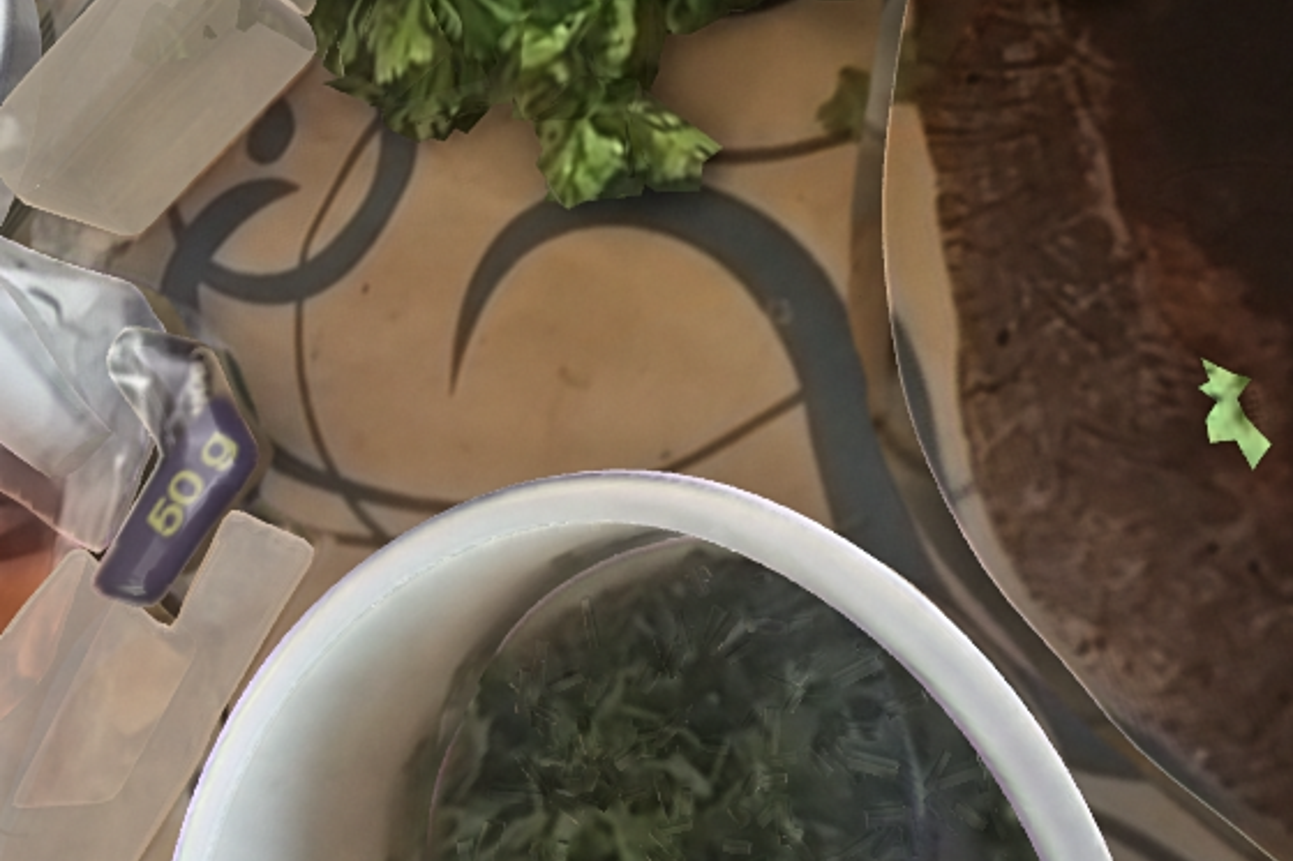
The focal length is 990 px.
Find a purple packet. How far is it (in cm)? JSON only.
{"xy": [206, 478], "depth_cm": 24.8}
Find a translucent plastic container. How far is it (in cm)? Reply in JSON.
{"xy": [118, 91], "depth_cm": 27.1}
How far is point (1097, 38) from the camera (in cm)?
21.1
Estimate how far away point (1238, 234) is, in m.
0.196
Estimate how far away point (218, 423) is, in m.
0.257
